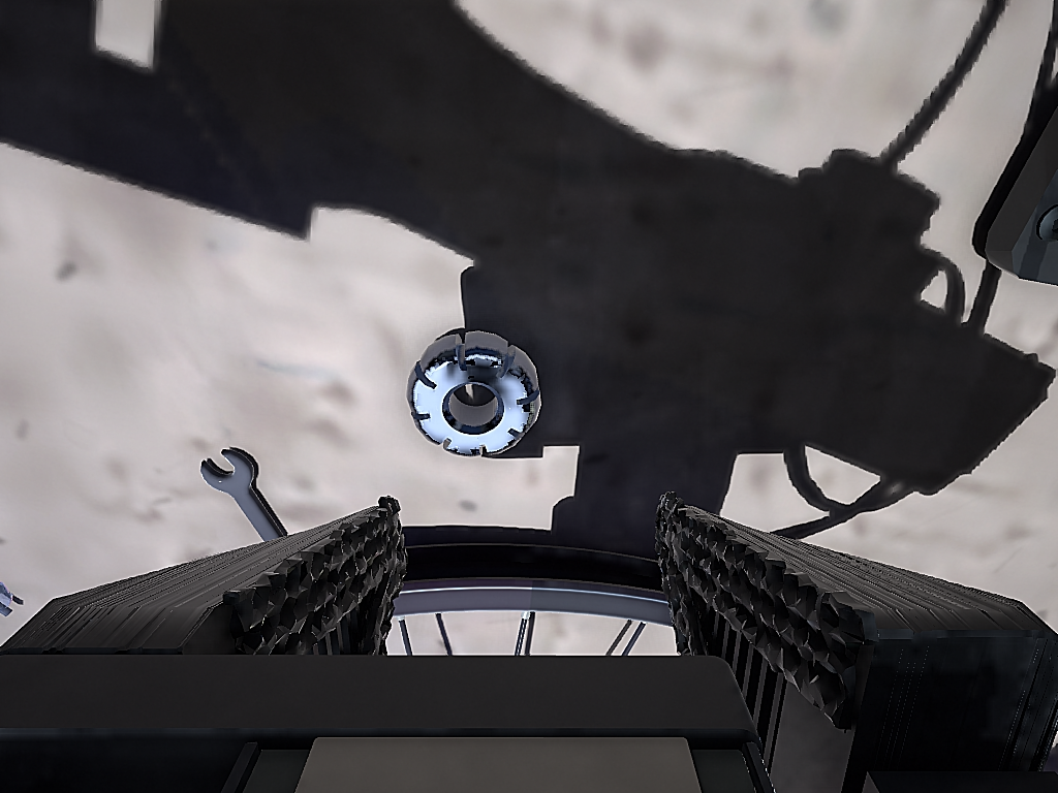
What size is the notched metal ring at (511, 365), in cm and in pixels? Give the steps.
Physical span ≈ 3.8 cm
Edges: (408, 404), (538, 384)
Span in pixels = sqrt((538 - 408)^2 + (404 - 384)^2) = 132 px
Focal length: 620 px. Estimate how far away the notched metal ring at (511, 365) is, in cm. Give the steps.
Distance = focal length * physical span / span in pixels = 620 * 3.8 / 132 = 17.8 cm
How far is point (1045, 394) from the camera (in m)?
0.204
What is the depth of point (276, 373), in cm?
19.0
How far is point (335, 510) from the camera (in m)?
0.218
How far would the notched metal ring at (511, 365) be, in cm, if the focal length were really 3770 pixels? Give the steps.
Distance = focal length * physical span / span in pixels = 3770 * 3.8 / 132 = 108.5 cm
